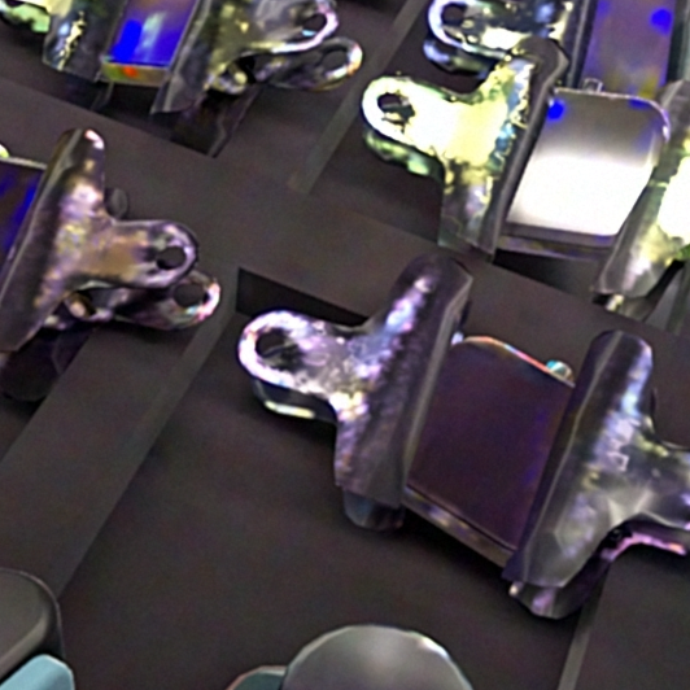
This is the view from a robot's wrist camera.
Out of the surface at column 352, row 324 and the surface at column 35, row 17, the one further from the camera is the surface at column 35, row 17.
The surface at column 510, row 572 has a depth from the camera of 24cm.
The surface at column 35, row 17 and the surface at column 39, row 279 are 11cm apart.
